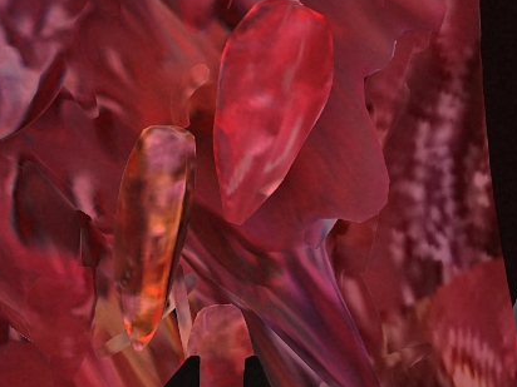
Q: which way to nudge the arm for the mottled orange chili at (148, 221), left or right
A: left
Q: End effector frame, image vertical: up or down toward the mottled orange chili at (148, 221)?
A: up
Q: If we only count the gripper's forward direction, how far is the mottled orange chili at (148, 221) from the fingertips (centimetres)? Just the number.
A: 2.8
